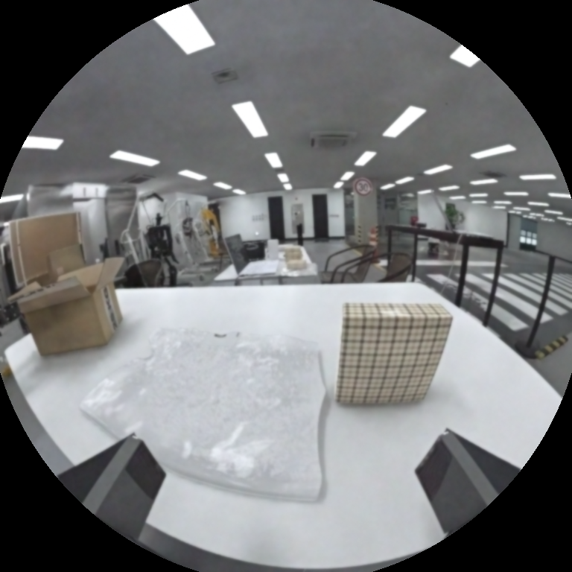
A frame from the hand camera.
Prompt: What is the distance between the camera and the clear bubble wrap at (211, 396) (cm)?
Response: about 18.1 centimeters

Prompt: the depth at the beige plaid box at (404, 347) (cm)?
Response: about 15.1 centimeters

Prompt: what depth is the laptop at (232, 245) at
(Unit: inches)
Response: about 47.2 inches

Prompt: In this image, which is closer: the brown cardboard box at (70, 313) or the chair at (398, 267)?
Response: the brown cardboard box

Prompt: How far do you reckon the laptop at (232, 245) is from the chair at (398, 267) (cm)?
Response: about 119.1 centimeters

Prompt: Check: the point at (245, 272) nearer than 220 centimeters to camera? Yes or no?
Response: yes

